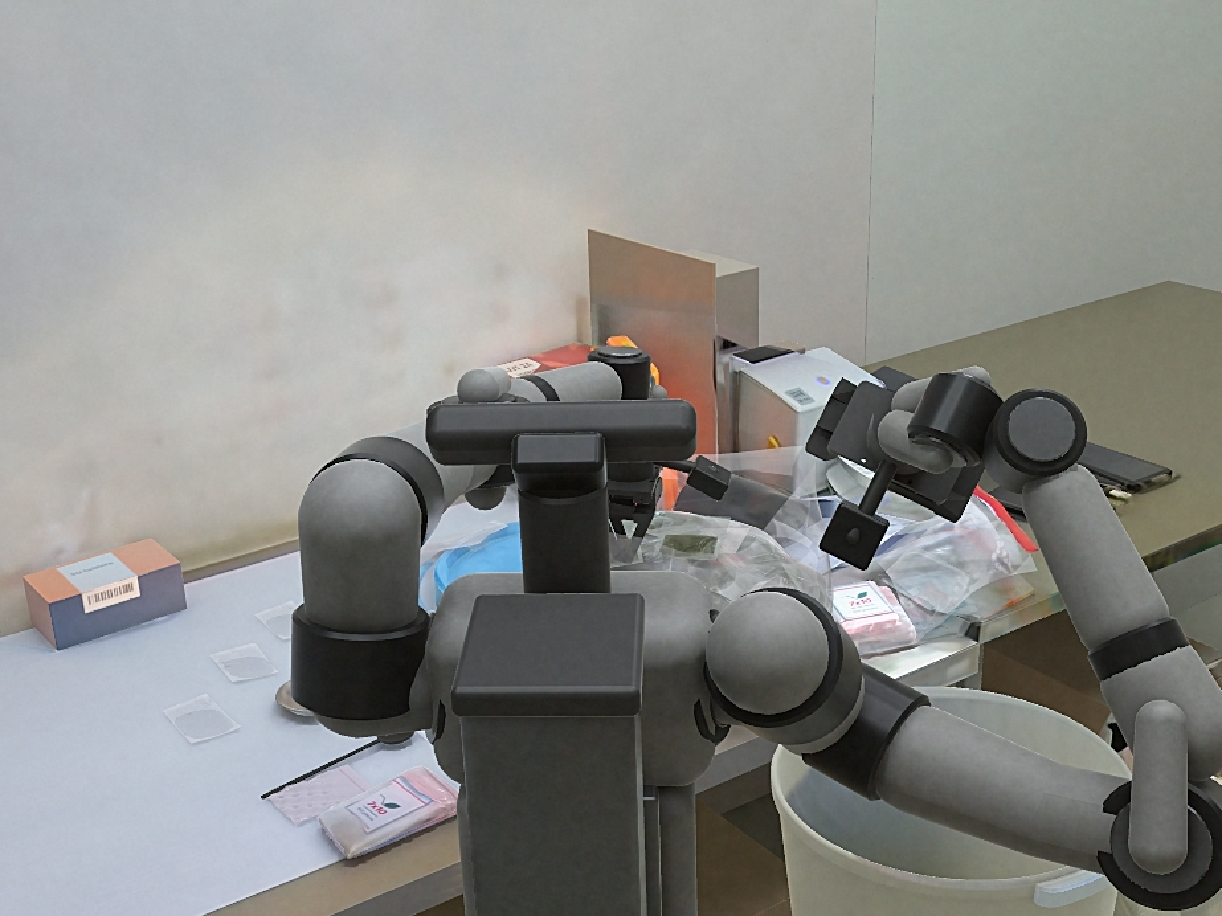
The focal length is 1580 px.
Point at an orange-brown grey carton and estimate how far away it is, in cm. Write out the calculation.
Pixel: (97, 589)
Edges: (30, 616), (181, 571)
Apparent size = √((181 - 30)² + (616 - 571)²) = 158 px
Physical size ≈ 19.4 cm
Distance from the camera = focal length × physical size / apparent size = 1580 × 19.4 / 158 = 194.0 cm
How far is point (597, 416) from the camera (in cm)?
103.0
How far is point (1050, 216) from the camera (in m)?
2.910
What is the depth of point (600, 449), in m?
1.013
